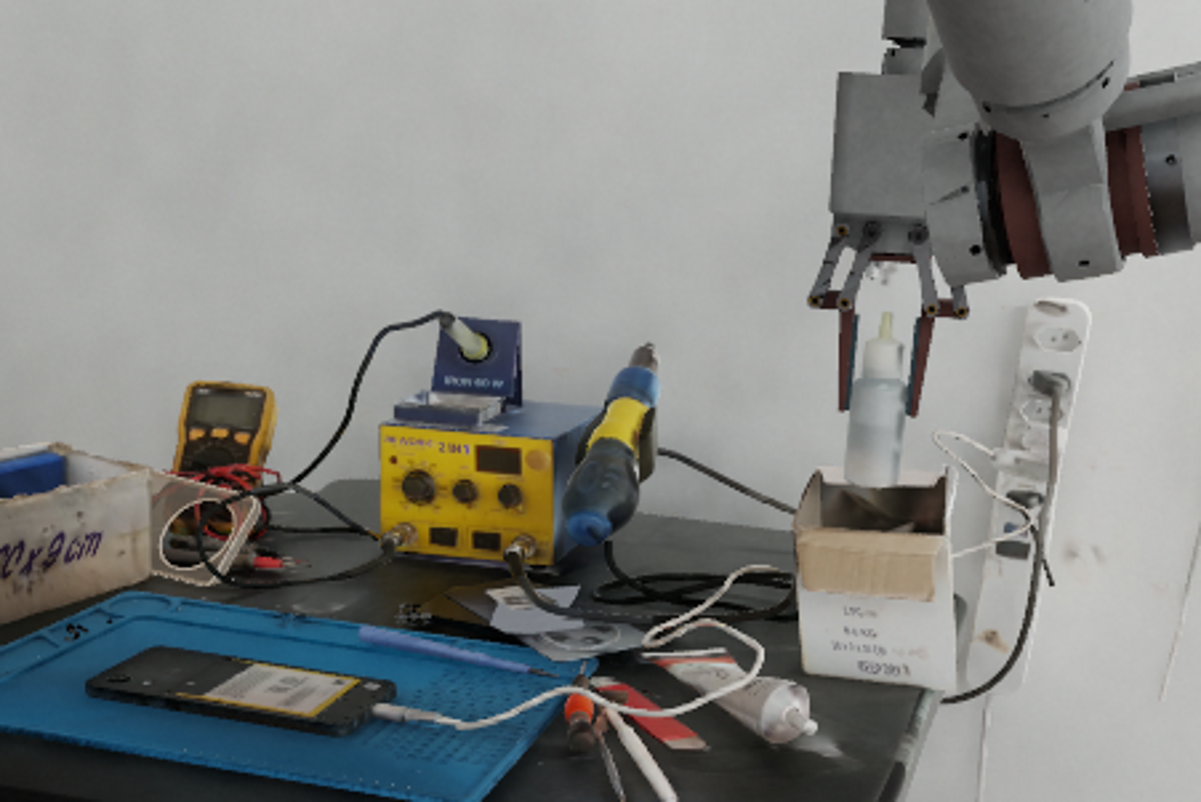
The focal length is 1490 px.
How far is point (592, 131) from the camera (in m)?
1.329
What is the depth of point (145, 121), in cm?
146.2
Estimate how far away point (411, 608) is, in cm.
104.4
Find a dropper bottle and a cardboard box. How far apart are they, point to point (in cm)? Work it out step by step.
Dropper bottle: pixel (880, 454), depth ≈ 94.5 cm
Cardboard box: pixel (901, 616), depth ≈ 96.2 cm
Difference in the image plane ≈ 10.4 cm
Depth difference = 96.2 - 94.5 = 1.7 cm
Total distance = sqrt(difference in the image plane^2 + depth difference^2) = sqrt(10.4^2 + 1.7^2) = 10.5 cm
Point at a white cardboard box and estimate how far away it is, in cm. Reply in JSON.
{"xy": [110, 512], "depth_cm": 104.9}
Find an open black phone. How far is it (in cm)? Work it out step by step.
Location: (323, 704)
Edge pixels: (107, 669), (436, 720)
Apparent span = sqrt((436 - 107)^2 + (720 - 669)^2) = 333 px
Real span ≈ 20.8 cm
Depth = focal length * real span / apparent span = 1490 * 20.8 / 333 = 93.1 cm
